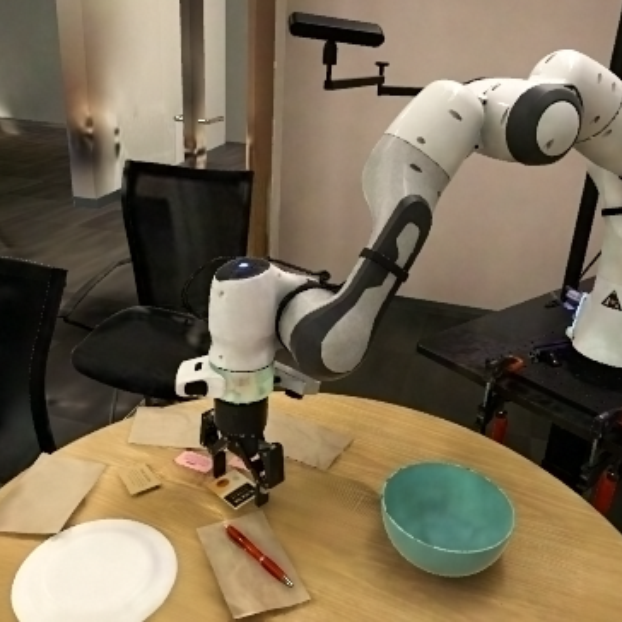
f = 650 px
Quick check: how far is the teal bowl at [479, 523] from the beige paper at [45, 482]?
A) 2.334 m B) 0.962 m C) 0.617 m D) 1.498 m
C
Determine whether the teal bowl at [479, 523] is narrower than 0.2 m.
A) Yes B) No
A
